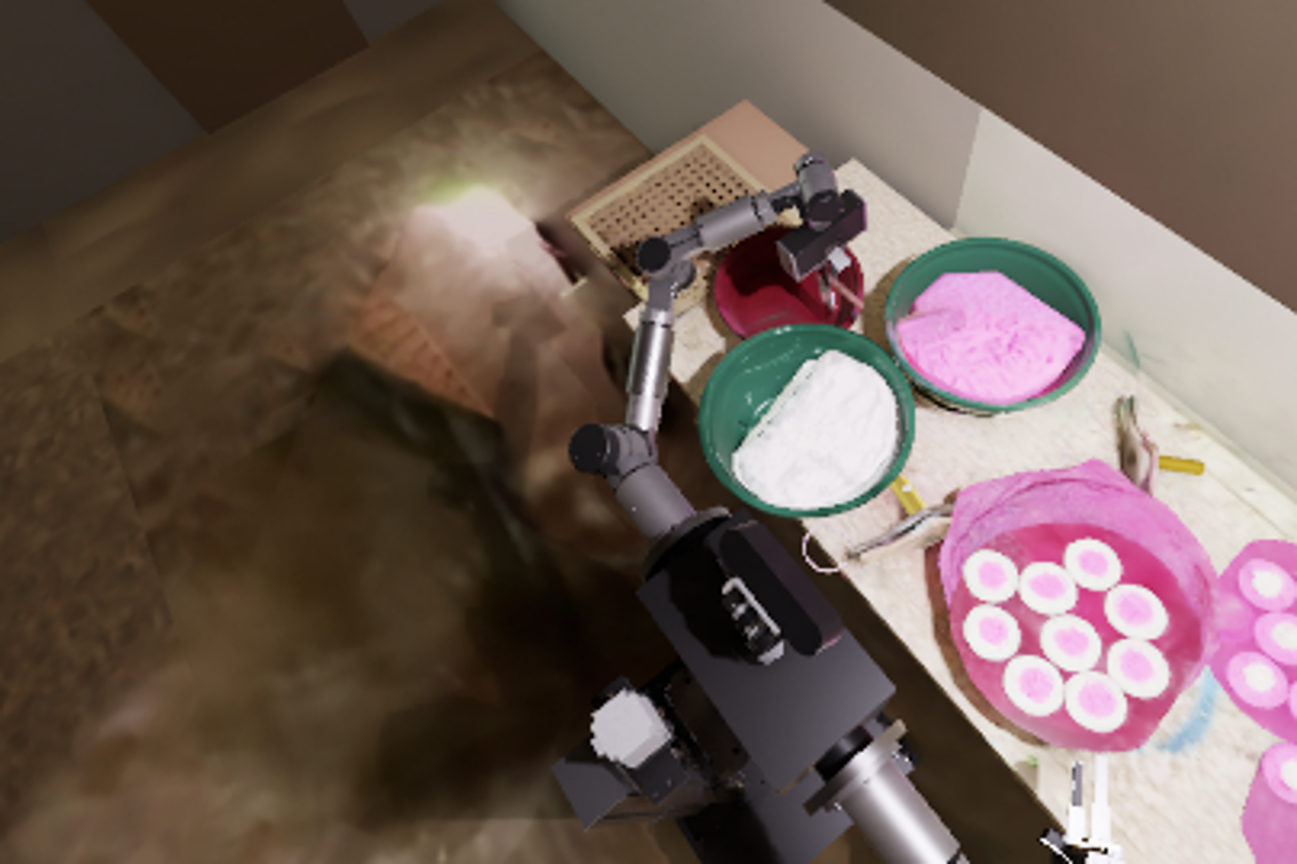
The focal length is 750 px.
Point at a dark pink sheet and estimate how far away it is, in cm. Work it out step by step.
Location: (1041, 602)
Endpoints: (1017, 725), (1125, 536)
Apparent size = √((1125 - 1017)² + (725 - 536)²) = 218 px
Real size ≈ 35.2 cm
Depth = focal length × real size / apparent size = 750 × 35.2 / 218 = 121.1 cm
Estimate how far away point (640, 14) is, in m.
2.369
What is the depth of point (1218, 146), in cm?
104.7
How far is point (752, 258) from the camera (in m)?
1.638
